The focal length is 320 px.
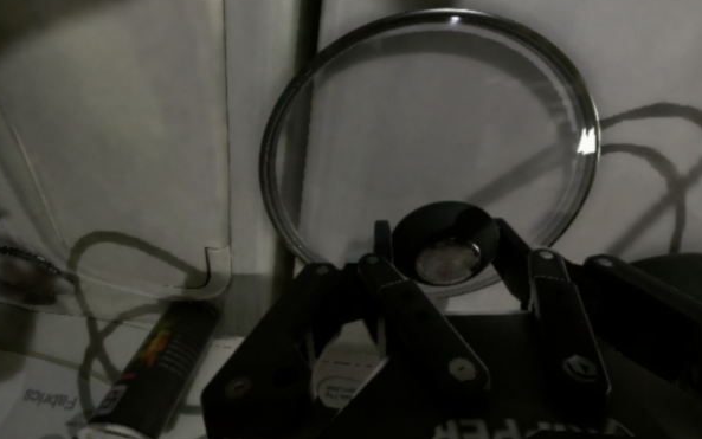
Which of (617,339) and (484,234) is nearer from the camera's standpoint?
(617,339)

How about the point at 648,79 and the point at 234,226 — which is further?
the point at 234,226

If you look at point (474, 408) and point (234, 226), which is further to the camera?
point (234, 226)

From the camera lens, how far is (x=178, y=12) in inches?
5.45

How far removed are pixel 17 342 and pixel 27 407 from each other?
51mm

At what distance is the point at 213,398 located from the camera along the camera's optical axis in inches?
2.93

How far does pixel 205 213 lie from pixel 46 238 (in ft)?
0.376

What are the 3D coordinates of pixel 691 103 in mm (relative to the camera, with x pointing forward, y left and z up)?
(147, -185, 62)

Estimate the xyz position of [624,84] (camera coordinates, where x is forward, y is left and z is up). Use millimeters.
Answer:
(145, -143, 70)

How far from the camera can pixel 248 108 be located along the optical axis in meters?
0.168

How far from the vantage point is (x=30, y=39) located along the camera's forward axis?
0.148 m

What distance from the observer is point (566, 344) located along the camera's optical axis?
2.80 inches

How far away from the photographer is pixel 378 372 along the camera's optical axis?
7.8cm

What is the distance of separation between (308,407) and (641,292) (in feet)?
0.338

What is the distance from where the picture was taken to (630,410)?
6.2cm

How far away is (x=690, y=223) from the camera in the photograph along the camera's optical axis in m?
0.196

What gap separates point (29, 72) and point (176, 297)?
6.50 inches
